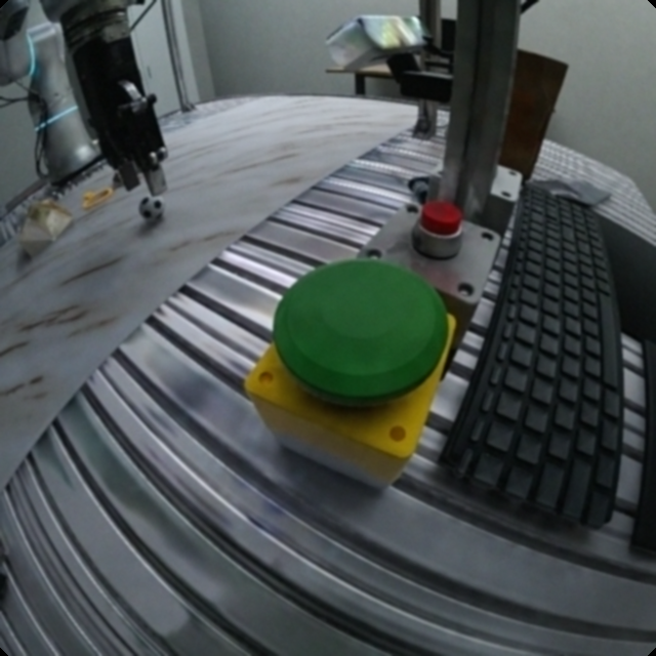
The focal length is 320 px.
How much farther than the green button box located at (330,387) is the crumpled gold packet located at (52,216) from the camera (centimetres)? Tell me briefly.
The crumpled gold packet located at (52,216) sits 25.6 cm further back.
I need the actual distance from pixel (3,476) to the green button box located at (330,387), not the on-screen one. Use centimetres. Tell me briefly.
It's about 28.6 cm.
What distance is pixel (532,387) from the camera at (centimetres)? Tell me briefly.
It's roughly 15.2 cm from the lens.
Depth reading at the black keyboard located at (568,374) (centimetres)? Tell me briefly.
15.4 cm from the camera.
Could you tell me how far apart the crumpled gold packet located at (52,216) and pixel (534,373) really are (centimetres)? Tell me briefly.
About 62.8 cm, straight-line.
I'm wondering how far the black keyboard located at (568,374) is from pixel (541,602). Use centimetres. Tell me briefly.
Around 13.6 cm, point to point.
What's the depth of pixel (383,188) in this frame (centimetres)? Tell me briefly.
Depth: 35.1 cm.
